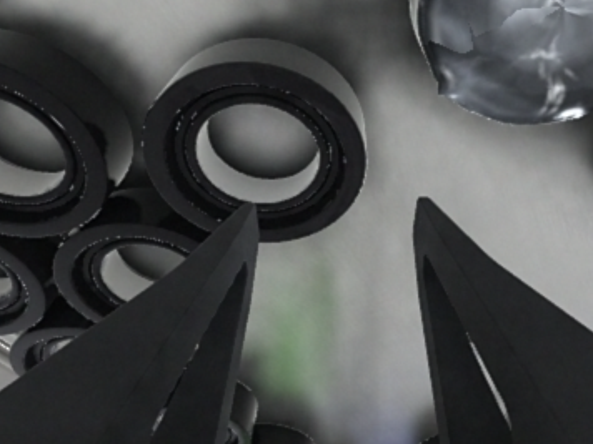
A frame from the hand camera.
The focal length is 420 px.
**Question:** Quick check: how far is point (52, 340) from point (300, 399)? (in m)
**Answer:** Looks like 0.143 m.

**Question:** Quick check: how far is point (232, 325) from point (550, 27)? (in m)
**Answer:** Looks like 0.110 m.

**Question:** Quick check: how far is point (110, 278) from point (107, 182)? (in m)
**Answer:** Looks like 0.063 m.

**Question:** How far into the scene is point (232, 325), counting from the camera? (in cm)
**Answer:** 10.7 cm.

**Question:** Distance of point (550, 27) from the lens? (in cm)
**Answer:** 9.4 cm or so.

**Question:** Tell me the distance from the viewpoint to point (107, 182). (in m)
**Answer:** Around 0.149 m.

